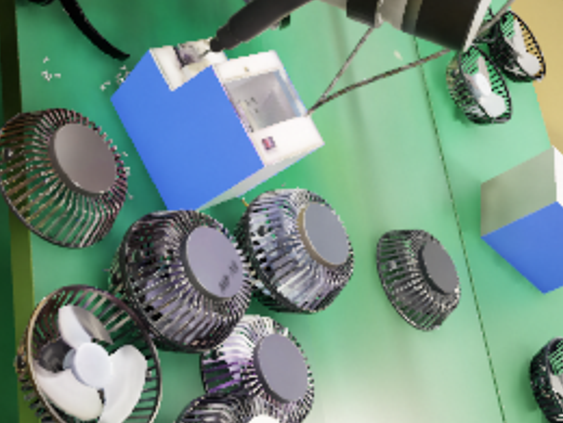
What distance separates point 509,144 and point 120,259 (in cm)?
105.7

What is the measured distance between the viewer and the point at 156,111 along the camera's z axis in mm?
1105

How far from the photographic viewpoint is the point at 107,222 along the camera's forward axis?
1.005m

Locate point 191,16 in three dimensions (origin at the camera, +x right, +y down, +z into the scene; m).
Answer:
(-0.112, -0.240, 1.315)

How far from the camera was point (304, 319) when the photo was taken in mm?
1224

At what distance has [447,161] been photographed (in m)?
1.662

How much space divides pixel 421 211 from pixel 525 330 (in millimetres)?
261

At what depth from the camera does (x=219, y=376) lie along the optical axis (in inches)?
41.23

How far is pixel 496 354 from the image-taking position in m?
1.524

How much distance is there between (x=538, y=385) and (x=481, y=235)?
250 millimetres

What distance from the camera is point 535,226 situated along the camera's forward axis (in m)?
1.603

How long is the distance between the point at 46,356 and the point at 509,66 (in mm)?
1299

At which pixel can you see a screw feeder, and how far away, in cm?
(211, 100), 106.6 cm

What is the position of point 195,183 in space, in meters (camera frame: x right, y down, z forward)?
(-0.090, -0.029, 1.100)

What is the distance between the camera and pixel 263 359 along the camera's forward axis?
1060 millimetres
